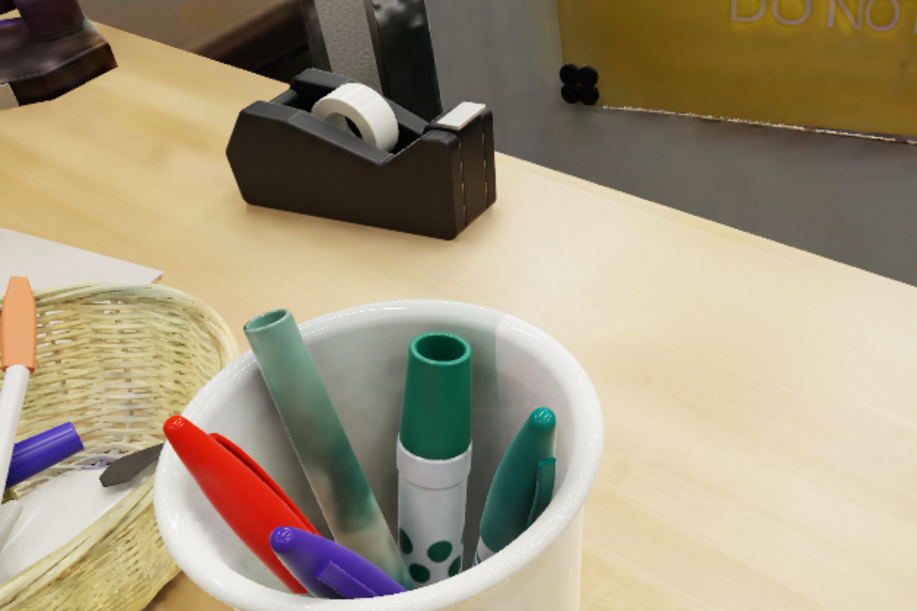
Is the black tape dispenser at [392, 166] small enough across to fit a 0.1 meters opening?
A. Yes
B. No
A
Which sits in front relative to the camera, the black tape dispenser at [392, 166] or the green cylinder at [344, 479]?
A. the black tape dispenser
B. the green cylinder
B
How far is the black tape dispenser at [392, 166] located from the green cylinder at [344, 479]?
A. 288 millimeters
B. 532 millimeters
A
